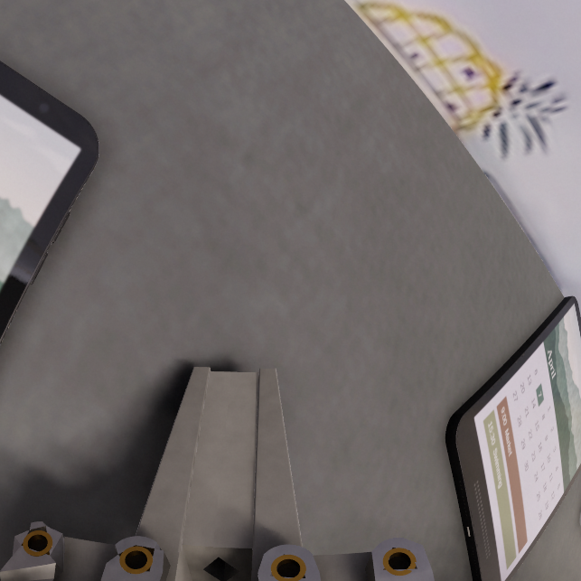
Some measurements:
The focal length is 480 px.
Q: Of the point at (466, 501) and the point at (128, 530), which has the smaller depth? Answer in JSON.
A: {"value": "point at (128, 530)"}
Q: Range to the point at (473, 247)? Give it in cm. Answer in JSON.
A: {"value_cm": 24.5}
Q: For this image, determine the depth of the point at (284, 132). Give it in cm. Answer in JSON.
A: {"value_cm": 17.4}
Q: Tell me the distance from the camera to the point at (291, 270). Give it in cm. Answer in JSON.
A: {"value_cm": 17.0}
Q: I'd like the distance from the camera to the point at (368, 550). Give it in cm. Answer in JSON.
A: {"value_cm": 18.0}
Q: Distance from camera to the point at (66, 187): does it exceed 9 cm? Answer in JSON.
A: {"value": true}
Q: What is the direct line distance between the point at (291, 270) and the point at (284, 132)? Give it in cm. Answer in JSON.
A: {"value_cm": 5.3}
